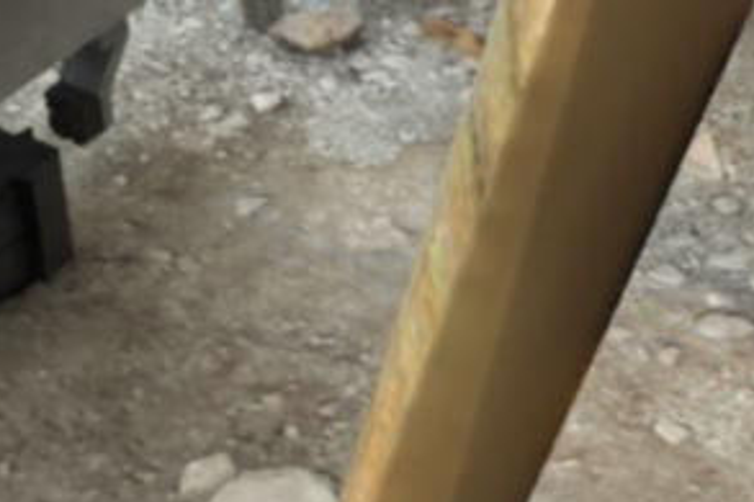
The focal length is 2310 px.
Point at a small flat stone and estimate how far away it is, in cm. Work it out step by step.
Pixel: (335, 21)
Edge pixels: (270, 36), (365, 24)
Span in the image = sqrt((365 - 270)^2 + (36 - 24)^2) = 96 px
True span: about 3.9 cm
Depth = focal length * true span / span in the image = 2310 * 3.9 / 96 = 93.8 cm
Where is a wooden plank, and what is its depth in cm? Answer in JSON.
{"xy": [549, 248], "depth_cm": 37.1}
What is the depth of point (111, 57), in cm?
78.5
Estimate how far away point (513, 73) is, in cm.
34.1
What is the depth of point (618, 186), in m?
0.370
